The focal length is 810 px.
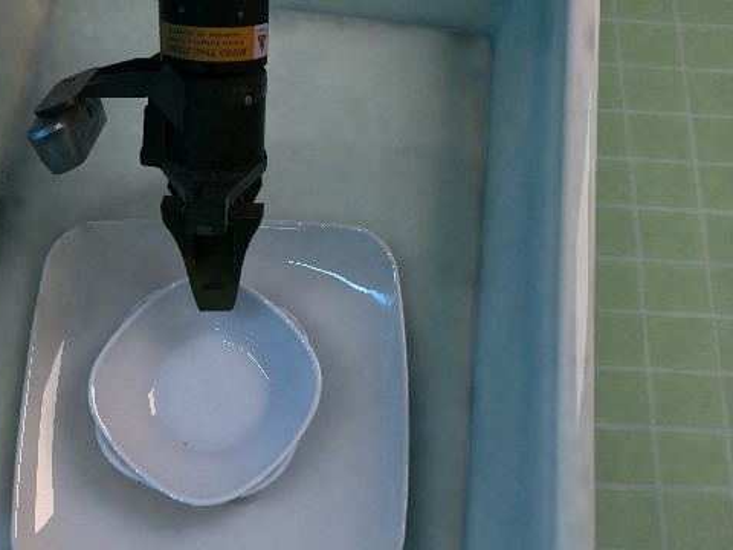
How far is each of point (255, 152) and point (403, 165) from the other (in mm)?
171

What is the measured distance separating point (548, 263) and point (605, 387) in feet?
0.52

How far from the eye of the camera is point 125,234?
52.6cm

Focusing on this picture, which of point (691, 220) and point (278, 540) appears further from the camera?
point (691, 220)

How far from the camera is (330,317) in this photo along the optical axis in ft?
1.75

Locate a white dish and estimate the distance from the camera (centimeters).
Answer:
[168, 378], 50.3 centimeters

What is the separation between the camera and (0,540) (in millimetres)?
478

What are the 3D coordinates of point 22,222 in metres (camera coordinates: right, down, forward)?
(-0.238, -0.036, 0.544)

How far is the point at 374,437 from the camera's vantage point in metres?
0.51

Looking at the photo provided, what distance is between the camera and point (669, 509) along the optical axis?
0.53 m

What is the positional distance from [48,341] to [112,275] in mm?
59

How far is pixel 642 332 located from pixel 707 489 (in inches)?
4.25

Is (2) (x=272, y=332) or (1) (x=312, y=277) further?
(1) (x=312, y=277)

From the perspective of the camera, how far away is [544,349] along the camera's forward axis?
41.6 centimetres

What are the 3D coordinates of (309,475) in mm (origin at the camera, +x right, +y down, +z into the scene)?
(-36, 125, 499)

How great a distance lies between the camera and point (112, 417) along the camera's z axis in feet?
1.54

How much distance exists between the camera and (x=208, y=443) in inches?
19.39

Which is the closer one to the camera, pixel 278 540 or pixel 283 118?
pixel 278 540
